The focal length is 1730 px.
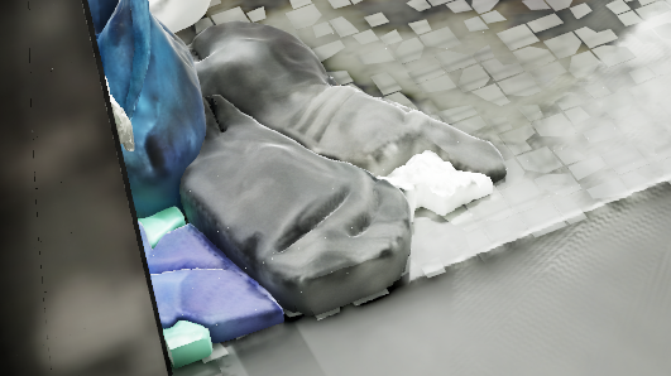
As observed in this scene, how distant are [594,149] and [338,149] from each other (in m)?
0.353

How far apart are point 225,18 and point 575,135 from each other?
1.940 feet

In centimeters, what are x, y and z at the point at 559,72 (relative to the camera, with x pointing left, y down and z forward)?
(-31.9, -16.5, 247.3)

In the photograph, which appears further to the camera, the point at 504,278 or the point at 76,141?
the point at 504,278

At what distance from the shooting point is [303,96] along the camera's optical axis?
2.359m

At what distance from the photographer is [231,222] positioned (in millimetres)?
2193

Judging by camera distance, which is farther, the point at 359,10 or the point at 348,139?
the point at 359,10

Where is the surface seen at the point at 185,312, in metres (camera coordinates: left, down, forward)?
(0.185, 0.153, 2.131)

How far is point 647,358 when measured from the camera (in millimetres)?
2069

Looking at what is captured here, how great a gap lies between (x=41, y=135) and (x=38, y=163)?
1.43 inches

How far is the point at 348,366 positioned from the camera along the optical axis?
210.1 cm

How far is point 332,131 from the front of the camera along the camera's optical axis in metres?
2.294

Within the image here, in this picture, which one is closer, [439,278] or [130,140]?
[130,140]

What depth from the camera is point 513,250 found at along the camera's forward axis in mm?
2221

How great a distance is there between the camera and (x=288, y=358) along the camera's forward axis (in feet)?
6.948

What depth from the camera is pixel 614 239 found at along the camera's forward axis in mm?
2220

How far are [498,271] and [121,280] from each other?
498 mm
